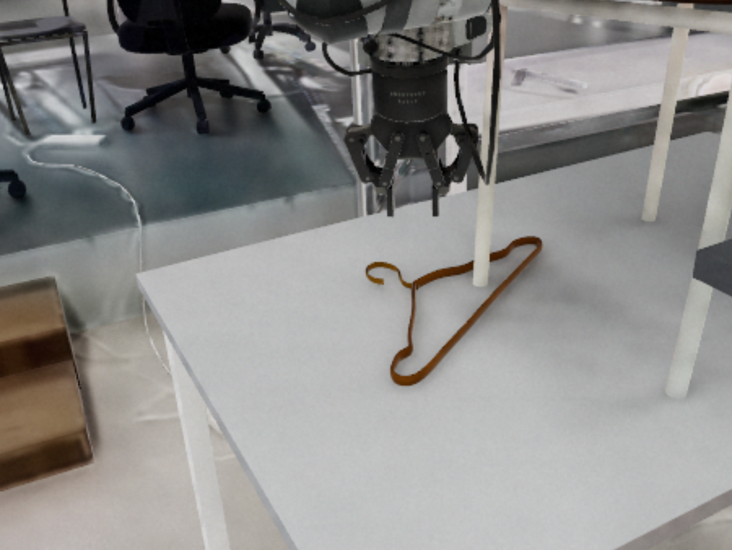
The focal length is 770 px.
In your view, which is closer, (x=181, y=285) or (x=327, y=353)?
(x=327, y=353)

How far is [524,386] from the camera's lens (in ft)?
2.796

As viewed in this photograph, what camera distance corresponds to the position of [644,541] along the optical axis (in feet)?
2.172

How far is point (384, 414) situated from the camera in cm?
82.0

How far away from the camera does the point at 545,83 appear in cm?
238.8

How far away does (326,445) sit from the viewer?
78.0 cm

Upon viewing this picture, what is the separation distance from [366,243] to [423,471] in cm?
53.0

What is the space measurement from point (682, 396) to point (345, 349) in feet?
1.253

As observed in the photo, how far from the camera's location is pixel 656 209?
4.010 ft

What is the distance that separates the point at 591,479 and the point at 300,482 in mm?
273

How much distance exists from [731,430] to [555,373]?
0.611 feet

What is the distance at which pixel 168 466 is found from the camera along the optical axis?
188.4 centimetres

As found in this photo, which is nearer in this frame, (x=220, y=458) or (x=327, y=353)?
(x=327, y=353)

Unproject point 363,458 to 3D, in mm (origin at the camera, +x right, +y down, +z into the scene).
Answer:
(-2, 180, 760)

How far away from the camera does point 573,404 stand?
0.820 meters

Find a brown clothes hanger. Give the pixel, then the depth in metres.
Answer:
(440, 272), 1.086 metres

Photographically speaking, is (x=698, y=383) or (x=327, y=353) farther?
(x=327, y=353)

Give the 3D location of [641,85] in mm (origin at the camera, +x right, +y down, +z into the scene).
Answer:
(831, -571, 2312)
